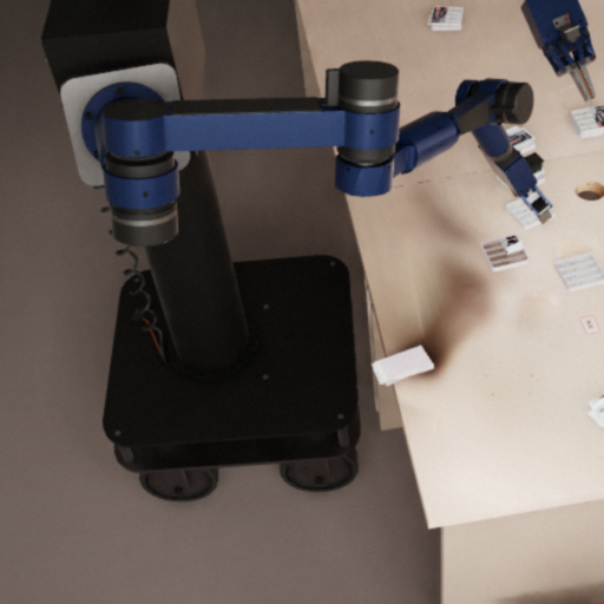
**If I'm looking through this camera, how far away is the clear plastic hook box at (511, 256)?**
about 5.7 feet

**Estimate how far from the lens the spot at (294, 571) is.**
about 7.3 feet

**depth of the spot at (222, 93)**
about 11.2 feet

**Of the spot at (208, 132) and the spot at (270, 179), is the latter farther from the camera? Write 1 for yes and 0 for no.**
1

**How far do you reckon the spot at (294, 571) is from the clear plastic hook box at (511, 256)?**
about 3.0 feet

